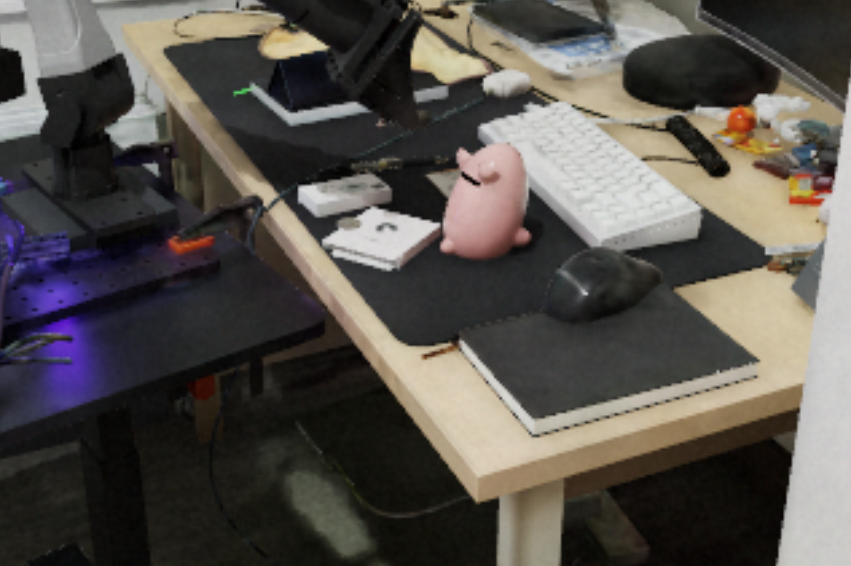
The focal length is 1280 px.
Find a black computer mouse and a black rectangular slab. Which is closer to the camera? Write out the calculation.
Black computer mouse: at (610, 283), depth ~ 111.8 cm
Black rectangular slab: at (551, 22), depth ~ 179.6 cm
Depths: 111.8 < 179.6
Closer to the camera: black computer mouse
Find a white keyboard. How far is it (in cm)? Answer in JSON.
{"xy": [583, 183], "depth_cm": 133.7}
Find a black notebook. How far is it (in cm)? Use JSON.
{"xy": [522, 371], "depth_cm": 104.3}
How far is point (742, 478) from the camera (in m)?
2.15
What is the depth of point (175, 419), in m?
2.30
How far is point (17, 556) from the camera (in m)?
1.97
